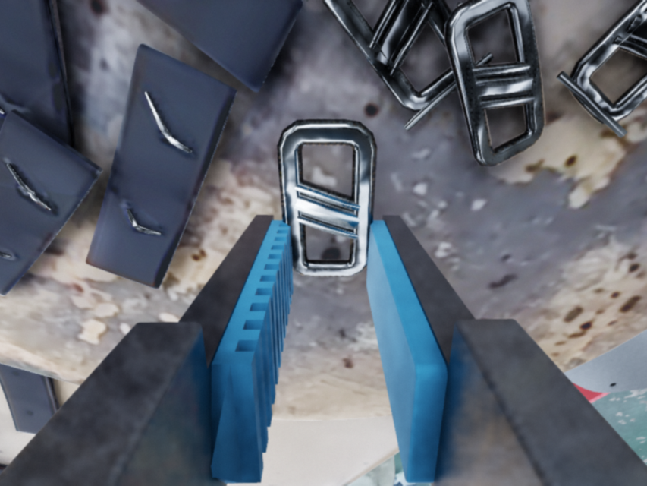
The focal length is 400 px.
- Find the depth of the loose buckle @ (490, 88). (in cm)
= 8.1
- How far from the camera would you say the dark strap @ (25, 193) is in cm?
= 9.8
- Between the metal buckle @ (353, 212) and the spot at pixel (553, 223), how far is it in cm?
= 6.4
